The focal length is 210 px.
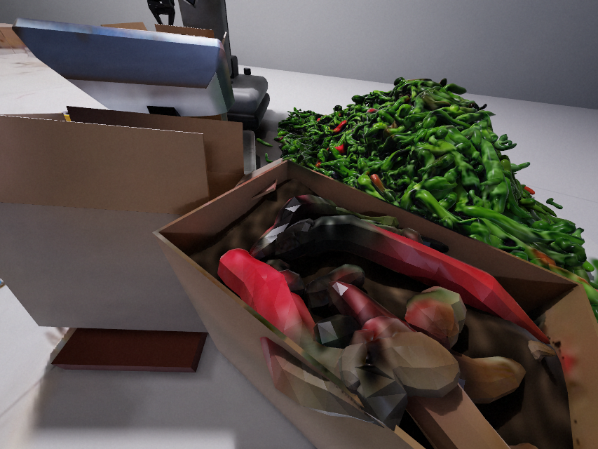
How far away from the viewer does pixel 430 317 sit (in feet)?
0.431

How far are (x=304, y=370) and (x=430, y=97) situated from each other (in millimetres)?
855

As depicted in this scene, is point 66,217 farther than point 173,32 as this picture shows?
No

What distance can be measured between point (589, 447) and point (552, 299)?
107mm

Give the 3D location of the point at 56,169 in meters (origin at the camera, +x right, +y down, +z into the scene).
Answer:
(-0.251, -0.058, 0.224)

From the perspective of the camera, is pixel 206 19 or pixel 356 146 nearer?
pixel 356 146

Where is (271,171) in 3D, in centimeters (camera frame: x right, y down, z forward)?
(-3.2, -6.4, 25.4)

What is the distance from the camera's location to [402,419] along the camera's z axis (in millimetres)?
114

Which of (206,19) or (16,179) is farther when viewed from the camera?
(206,19)

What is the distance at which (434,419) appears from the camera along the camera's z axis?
0.322 ft

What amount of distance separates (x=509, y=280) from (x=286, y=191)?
236 millimetres

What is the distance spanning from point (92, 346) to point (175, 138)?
0.362 meters

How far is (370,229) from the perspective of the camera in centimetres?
17.3

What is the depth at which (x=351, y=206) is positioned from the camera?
0.824 feet

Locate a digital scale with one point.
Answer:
(83, 55)

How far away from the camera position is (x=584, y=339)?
14.0 cm

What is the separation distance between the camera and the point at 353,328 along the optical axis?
5.36 inches

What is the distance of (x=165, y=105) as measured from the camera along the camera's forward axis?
37.0cm
